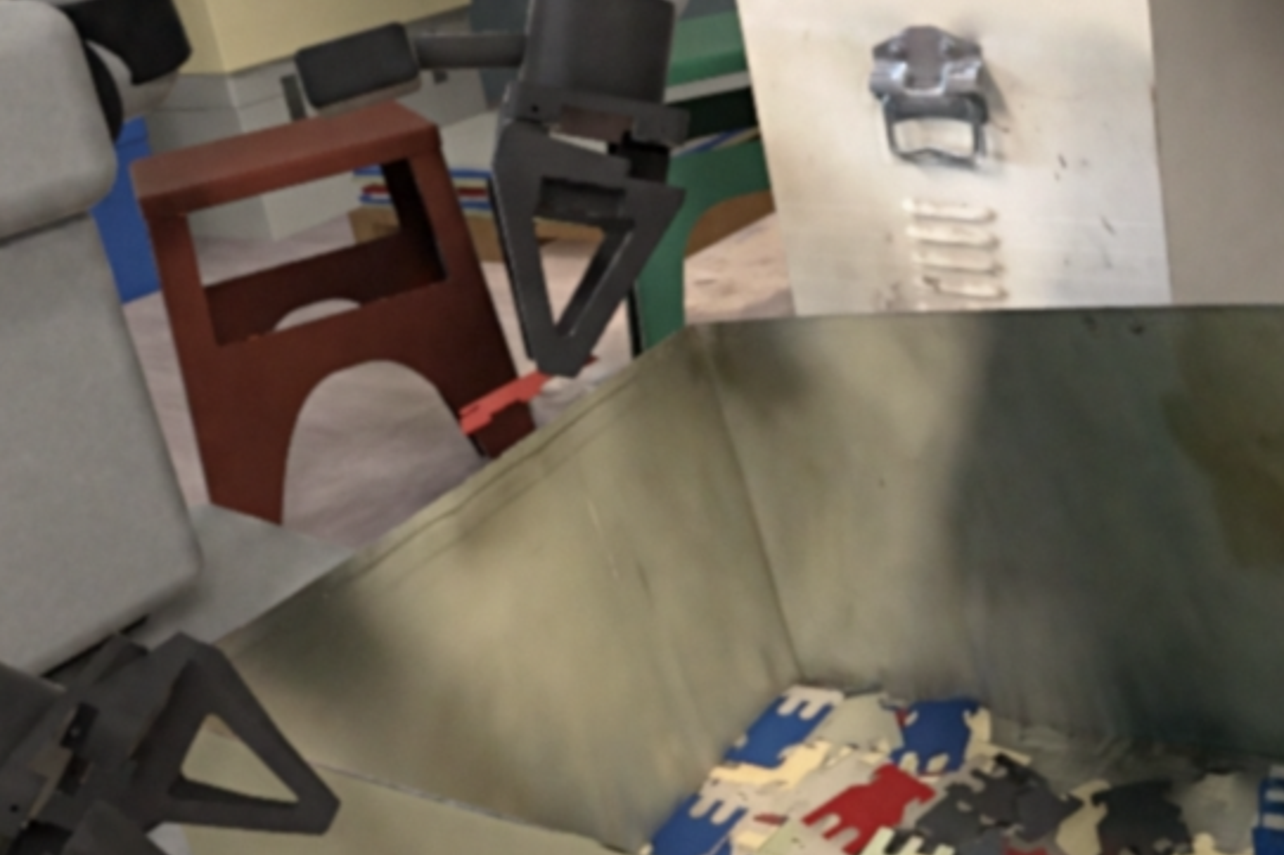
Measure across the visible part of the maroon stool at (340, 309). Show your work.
True span ≈ 30.0 cm
Opposite edges: (173, 350), (485, 275)
Span in the image = √((485 - 173)² + (350 - 275)²) = 321 px
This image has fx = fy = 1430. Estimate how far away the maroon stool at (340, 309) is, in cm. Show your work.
Depth = focal length × true span / span in the image = 1430 × 30.0 / 321 = 133.6 cm
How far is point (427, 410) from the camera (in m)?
1.956
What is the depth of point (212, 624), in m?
1.063
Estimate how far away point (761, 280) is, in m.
2.239
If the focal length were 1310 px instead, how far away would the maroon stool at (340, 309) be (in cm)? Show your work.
Depth = focal length × true span / span in the image = 1310 × 30.0 / 321 = 122.4 cm
